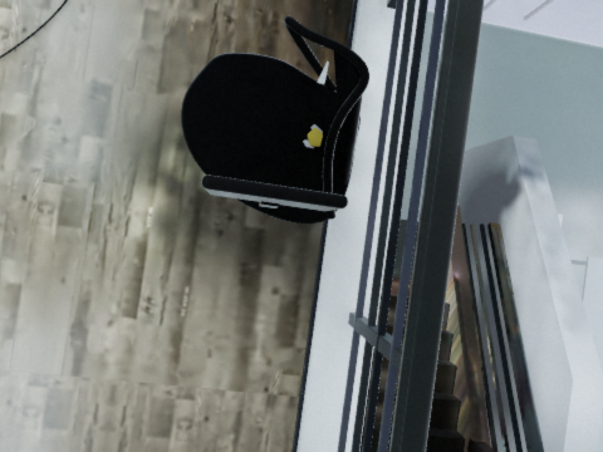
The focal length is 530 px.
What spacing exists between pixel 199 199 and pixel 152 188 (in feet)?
0.659

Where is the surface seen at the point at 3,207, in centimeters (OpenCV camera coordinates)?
(-123.9, -7.6, 225.2)

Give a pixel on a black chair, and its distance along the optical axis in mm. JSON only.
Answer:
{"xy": [264, 133], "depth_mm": 1913}

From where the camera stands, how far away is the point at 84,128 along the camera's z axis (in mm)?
2290

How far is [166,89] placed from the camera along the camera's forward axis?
2.329 metres

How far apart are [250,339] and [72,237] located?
0.875 metres

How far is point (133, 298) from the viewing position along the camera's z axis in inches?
91.03

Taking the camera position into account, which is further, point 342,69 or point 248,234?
point 248,234

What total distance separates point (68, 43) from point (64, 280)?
1003mm

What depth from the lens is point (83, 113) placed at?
228.9cm

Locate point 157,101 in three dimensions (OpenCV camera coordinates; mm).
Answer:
(-623, -541, 2324)

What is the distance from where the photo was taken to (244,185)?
1.493 m

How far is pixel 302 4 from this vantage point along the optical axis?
239.8 centimetres

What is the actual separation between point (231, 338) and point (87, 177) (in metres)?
0.927

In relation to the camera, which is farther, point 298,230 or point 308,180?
point 298,230

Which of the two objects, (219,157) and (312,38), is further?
(219,157)

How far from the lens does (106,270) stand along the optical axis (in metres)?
2.299

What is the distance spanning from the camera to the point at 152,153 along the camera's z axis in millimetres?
2322
